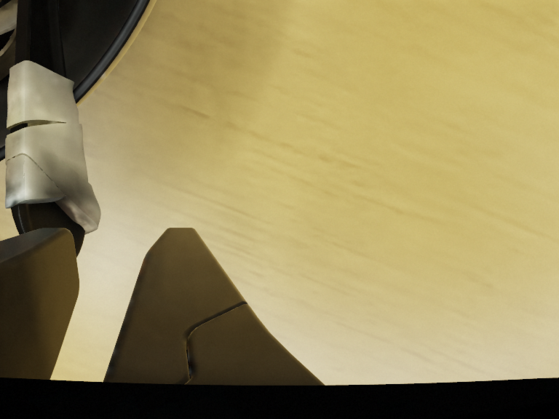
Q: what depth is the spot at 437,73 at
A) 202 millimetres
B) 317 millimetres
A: A)
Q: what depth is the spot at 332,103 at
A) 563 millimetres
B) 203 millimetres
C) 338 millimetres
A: B)
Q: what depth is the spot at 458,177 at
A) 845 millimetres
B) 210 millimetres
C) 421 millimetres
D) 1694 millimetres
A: B)
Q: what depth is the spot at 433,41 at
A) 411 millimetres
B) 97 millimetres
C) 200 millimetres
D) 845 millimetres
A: C)
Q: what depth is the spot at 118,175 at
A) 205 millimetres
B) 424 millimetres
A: A)
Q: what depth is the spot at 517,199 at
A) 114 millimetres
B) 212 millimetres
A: B)
